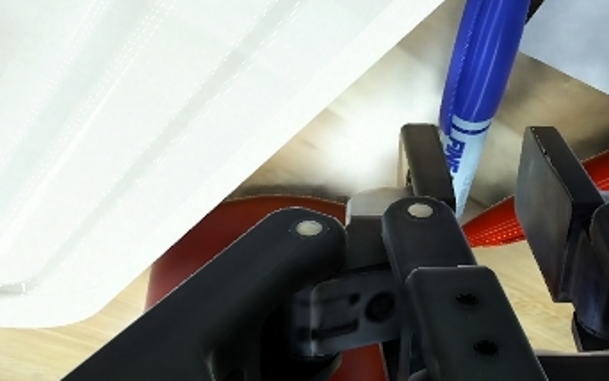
Which is the closer of the two, pixel (70, 358) or pixel (558, 31)?
=> pixel (558, 31)
What's the distance from my viewpoint to pixel (412, 225)?
=> ~118 millimeters
What's the depth of pixel (497, 34) in this frame?
=> ~142 millimeters
Between pixel (396, 159) and pixel (604, 9), which is nearer the lens?
=> pixel (604, 9)
distance camera pixel (390, 349)
=> ~126 millimeters
